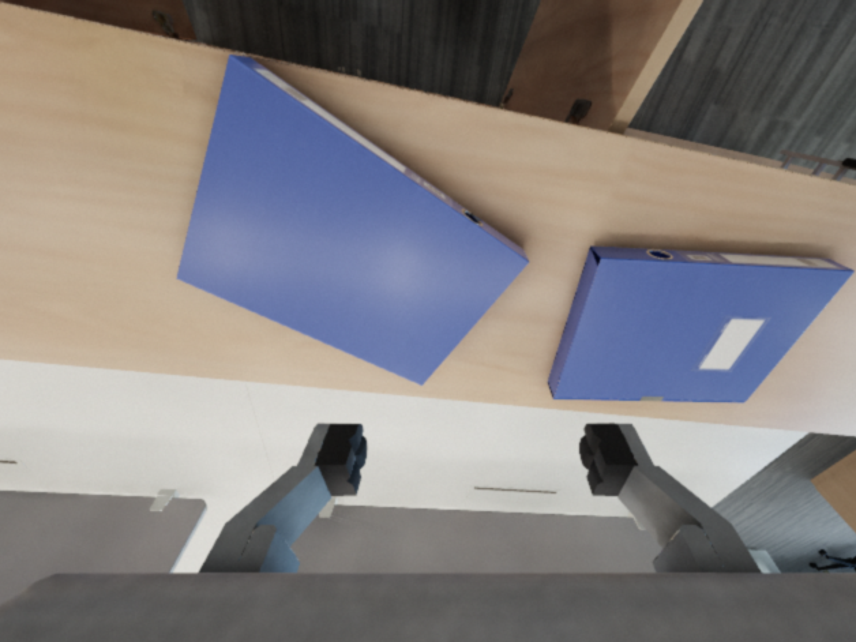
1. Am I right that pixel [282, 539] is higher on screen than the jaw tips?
no
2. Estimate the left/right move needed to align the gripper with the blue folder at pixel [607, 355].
right: 19.7 cm
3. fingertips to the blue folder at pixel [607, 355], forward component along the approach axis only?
27.7 cm
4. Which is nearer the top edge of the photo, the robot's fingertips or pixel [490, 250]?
pixel [490, 250]
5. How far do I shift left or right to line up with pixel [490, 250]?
right: 2.6 cm
